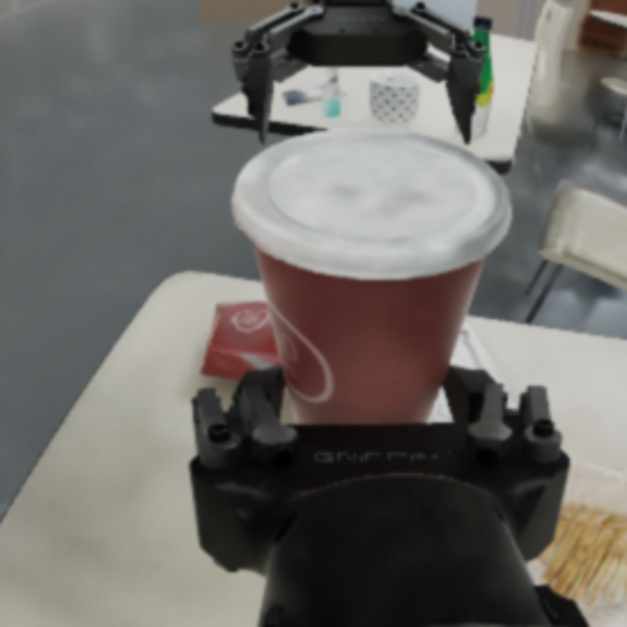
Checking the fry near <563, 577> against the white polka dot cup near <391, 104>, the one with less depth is the fry.
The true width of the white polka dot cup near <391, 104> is 9 cm.
